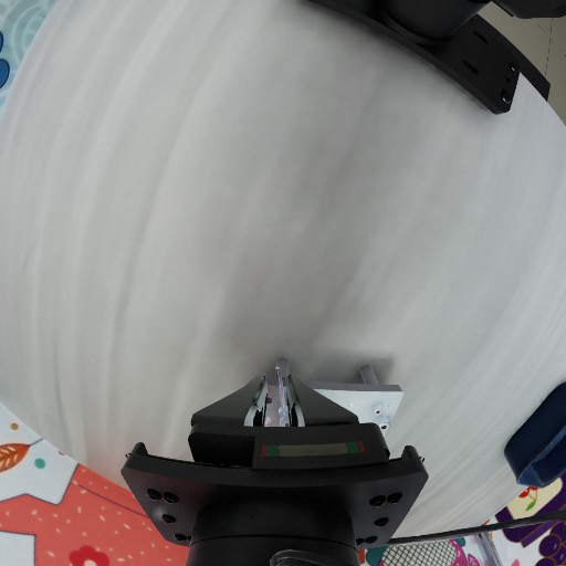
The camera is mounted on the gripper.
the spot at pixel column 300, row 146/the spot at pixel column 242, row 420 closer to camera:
spot at pixel column 242, row 420
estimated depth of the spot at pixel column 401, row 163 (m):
0.17
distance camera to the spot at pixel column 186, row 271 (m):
0.20
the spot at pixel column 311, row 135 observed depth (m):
0.17
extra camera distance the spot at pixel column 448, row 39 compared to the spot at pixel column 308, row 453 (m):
0.04
